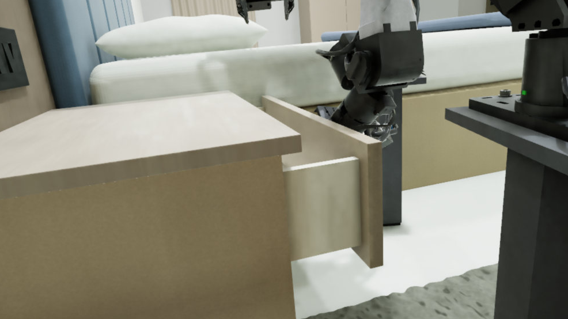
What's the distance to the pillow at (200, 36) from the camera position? 1.008 m.
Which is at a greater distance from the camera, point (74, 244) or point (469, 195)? Point (469, 195).
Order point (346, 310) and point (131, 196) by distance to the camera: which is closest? Point (131, 196).
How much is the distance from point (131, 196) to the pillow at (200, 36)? 0.750 m.
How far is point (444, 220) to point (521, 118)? 0.660 m.
